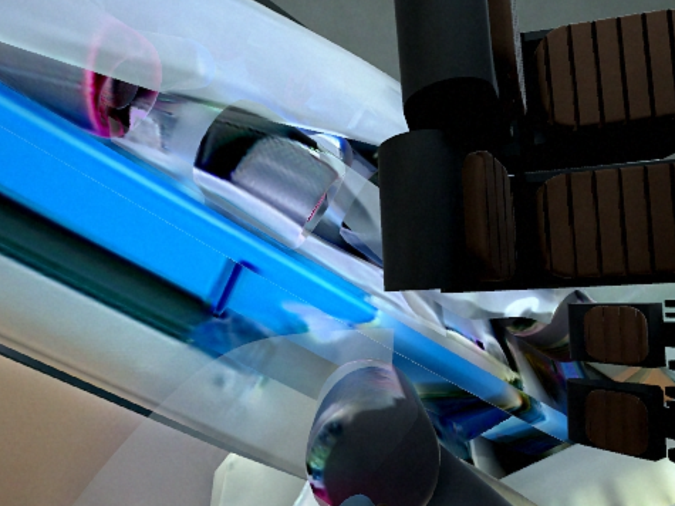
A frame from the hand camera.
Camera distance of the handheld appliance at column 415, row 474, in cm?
12.8 centimeters
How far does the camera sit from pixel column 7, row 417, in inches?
5.5 inches
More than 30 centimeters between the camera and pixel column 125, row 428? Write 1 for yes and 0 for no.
0
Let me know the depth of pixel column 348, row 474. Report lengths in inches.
5.1 inches
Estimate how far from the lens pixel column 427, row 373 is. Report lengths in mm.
215 millimeters
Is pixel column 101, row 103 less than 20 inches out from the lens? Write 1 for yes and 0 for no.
1
